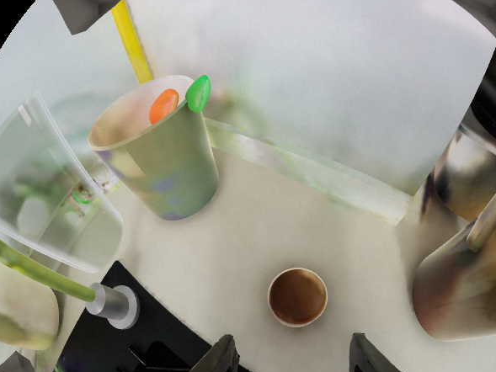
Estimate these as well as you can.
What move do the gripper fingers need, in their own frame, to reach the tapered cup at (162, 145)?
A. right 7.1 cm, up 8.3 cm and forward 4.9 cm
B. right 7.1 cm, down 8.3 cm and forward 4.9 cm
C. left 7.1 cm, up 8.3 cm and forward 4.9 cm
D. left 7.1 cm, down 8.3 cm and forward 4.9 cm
C
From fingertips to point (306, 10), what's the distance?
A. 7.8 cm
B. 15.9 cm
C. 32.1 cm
B
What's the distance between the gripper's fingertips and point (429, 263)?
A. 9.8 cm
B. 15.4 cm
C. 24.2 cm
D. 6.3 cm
A
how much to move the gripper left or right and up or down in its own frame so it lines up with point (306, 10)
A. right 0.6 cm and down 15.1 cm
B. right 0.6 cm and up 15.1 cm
B
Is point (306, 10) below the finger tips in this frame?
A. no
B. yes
A
